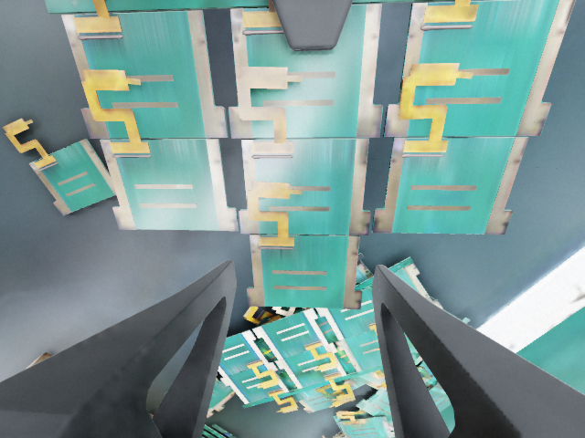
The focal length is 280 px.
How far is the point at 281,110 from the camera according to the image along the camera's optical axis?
96 millimetres

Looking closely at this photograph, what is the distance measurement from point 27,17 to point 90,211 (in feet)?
0.380

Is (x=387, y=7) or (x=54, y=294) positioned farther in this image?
(x=54, y=294)

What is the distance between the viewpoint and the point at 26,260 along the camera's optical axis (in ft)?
0.725

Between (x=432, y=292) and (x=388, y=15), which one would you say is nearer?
(x=388, y=15)

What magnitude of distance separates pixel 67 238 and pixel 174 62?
0.189 m

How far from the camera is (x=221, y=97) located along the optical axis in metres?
0.169

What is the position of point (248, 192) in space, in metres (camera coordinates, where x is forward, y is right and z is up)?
(0.109, -0.017, 0.010)

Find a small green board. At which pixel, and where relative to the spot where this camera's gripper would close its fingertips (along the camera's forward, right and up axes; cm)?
[278, 261], offset (0.7, -1.1, 0.4)

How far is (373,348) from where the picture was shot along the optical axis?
22.5cm

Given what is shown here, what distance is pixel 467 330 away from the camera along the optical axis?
2.52 inches

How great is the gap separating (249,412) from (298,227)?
27.1 cm

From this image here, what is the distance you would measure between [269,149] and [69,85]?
152 mm

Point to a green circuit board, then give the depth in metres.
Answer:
(309, 341), 0.226 metres

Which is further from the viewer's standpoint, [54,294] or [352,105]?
[54,294]

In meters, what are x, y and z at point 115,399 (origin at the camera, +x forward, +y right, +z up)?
(0.049, -0.031, -0.032)

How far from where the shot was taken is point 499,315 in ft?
0.750

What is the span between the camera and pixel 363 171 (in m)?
0.104

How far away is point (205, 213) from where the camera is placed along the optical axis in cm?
11.8
